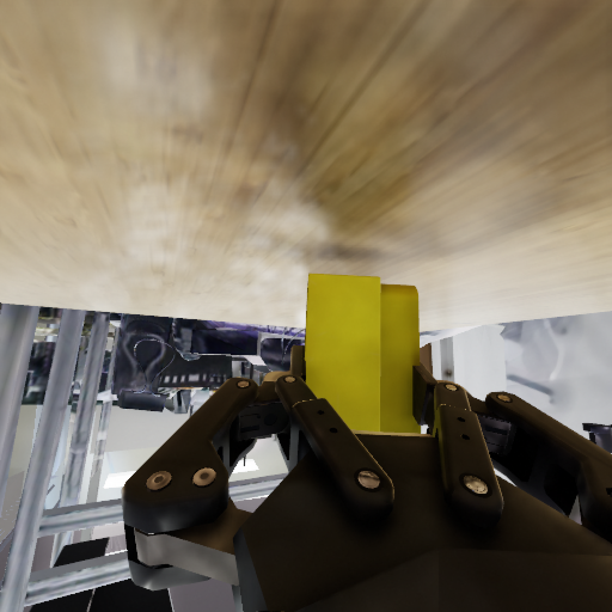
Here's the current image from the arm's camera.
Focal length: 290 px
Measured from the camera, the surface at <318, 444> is 8.0 cm away.
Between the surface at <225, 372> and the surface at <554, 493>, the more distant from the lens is the surface at <225, 372>.
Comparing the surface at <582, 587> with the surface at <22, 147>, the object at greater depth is the surface at <22, 147>.
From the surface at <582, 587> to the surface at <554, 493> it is 8.7 cm.
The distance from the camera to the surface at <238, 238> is 15.3 cm.
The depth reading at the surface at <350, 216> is 12.8 cm.
